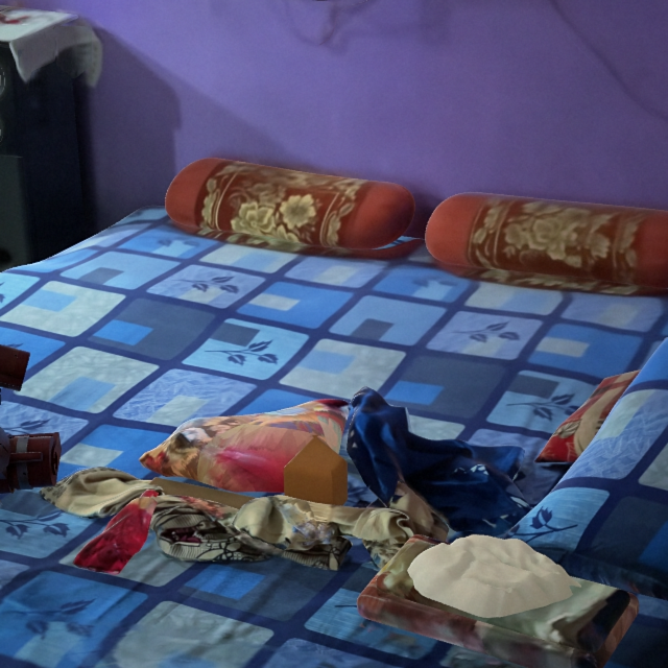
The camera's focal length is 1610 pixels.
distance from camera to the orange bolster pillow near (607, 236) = 3.44 m.
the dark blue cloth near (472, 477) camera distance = 2.60 m.
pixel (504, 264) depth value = 3.51 m.
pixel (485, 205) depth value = 3.58 m.
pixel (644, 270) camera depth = 3.40 m.
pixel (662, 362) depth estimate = 2.70 m.
